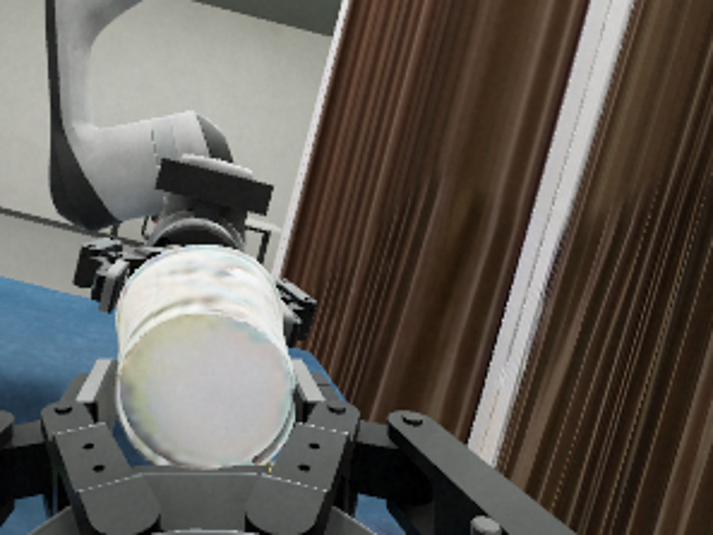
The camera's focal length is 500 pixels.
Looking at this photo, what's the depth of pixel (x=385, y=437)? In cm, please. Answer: 15
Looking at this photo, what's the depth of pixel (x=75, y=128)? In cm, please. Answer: 40
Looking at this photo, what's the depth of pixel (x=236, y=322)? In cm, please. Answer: 16
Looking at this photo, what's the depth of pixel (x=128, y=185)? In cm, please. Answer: 41
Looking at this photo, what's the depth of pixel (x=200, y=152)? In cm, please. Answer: 43
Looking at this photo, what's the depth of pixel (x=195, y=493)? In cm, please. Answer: 10
